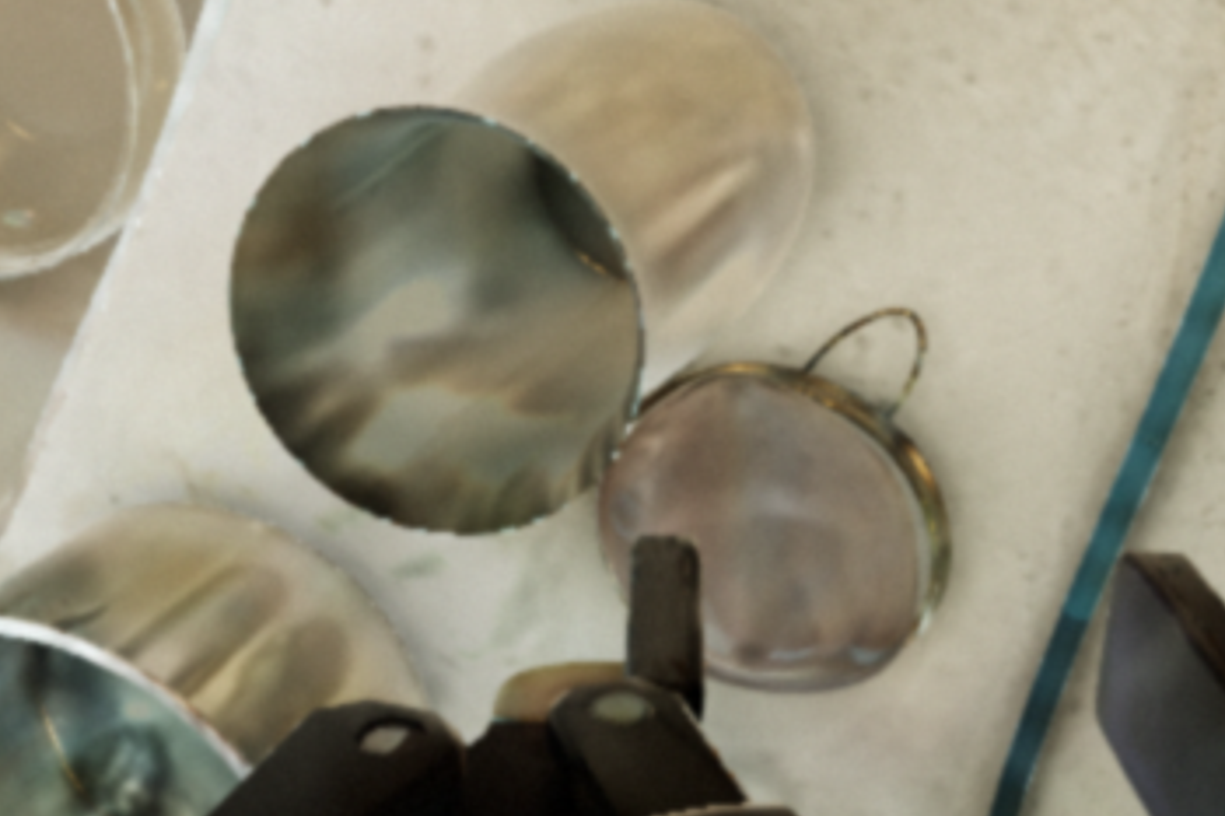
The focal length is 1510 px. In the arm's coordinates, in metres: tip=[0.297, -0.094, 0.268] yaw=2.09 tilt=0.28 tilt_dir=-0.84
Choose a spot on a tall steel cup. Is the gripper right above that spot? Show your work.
Tall steel cup: pixel (621, 183)
Going straight down, the gripper lands at: (1018, 169)
Gap right in the picture ≈ -0.065 m
Gap up in the picture ≈ 0.020 m
Picture right, in the arm's axes = (cos(yaw), sin(yaw)) = (cos(2.09), sin(2.09)) = (-0.496, 0.868)
Picture up, in the arm's axes = (-sin(yaw), cos(yaw)) = (-0.868, -0.496)
Move = gap right × picture right + gap up × picture up = -0.065 × (-0.496, 0.868) + 0.020 × (-0.868, -0.496) = (0.015, -0.066) m
Goal = tip + move = (0.297, -0.094) + (0.015, -0.066) = (0.312, -0.160) m
Length of the move = √(0.015² + (-0.066)²) = 0.068 m
Lined up (within 0.02 m)? 0.068 ≥ 0.02, so no
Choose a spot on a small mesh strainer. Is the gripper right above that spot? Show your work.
Small mesh strainer: pixel (831, 618)
Going straight down, the gripper lands at: (1018, 169)
Gap right in the picture ≈ -0.031 m
Gap up in the picture ≈ -0.109 m
Picture right, in the arm's axes = (cos(yaw), sin(yaw)) = (cos(2.09), sin(2.09)) = (-0.496, 0.868)
Picture up, in the arm's axes = (-sin(yaw), cos(yaw)) = (-0.868, -0.496)
Move = gap right × picture right + gap up × picture up = -0.031 × (-0.496, 0.868) + (-0.109) × (-0.868, -0.496) = (0.110, 0.027) m
Goal = tip + move = (0.297, -0.094) + (0.110, 0.027) = (0.407, -0.067) m
Length of the move = √(0.110² + 0.027²) = 0.113 m
Lined up (within 0.02 m)? 0.113 ≥ 0.02, so no
